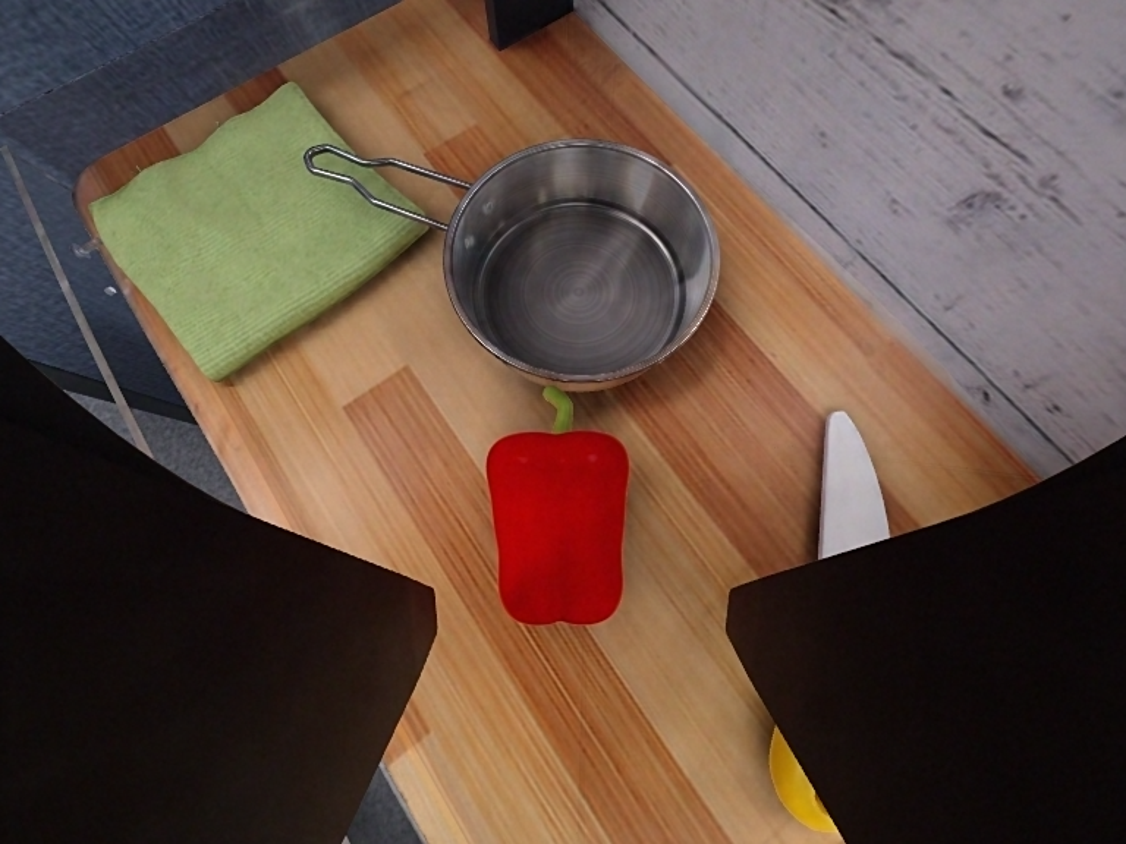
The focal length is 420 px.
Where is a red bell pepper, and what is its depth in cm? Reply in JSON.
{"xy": [582, 578], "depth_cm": 11.3}
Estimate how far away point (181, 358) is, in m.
0.172
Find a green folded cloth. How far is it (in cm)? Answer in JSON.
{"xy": [266, 265], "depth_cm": 16.9}
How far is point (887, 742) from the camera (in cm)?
5.1
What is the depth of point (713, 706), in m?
0.141
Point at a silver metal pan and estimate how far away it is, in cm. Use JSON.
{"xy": [606, 242], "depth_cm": 18.2}
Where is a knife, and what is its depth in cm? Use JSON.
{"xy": [849, 515], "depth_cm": 15.0}
